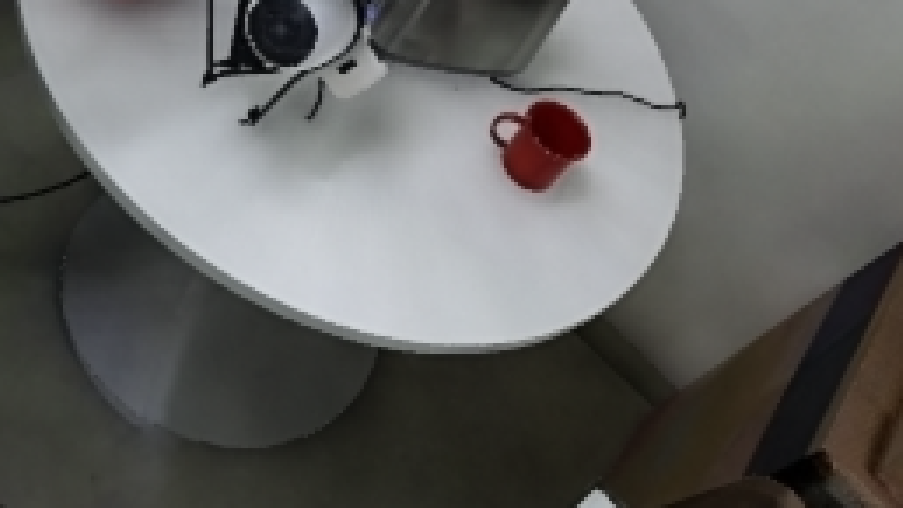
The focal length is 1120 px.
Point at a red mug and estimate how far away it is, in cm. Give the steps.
Position in the image: (558, 145)
Opposite edges: (500, 163), (584, 121)
Apparent size = √((584 − 500)² + (163 − 121)²) = 94 px
Physical size ≈ 11.7 cm
Distance = focal length × physical size / apparent size = 1120 × 11.7 / 94 = 139.4 cm
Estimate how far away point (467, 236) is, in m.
1.35
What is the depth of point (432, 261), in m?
1.31
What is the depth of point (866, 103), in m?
1.72
